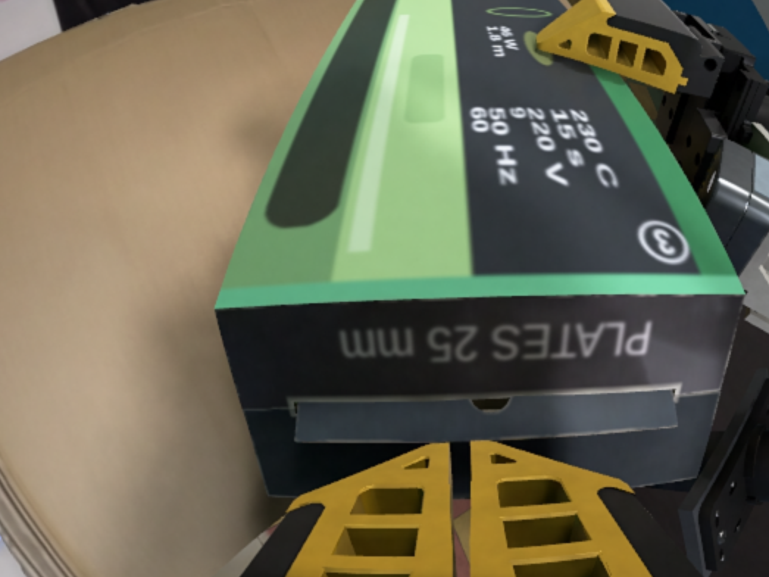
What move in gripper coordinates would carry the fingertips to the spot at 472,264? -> Go 3 millimetres to the right, 35 millimetres up and 23 millimetres forward.
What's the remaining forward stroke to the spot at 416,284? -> Still 18 millimetres.
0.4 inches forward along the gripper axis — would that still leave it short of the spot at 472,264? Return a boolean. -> True
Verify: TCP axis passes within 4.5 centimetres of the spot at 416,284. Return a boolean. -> True
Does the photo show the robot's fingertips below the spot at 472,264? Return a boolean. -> True.
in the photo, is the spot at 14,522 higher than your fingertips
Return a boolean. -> False.
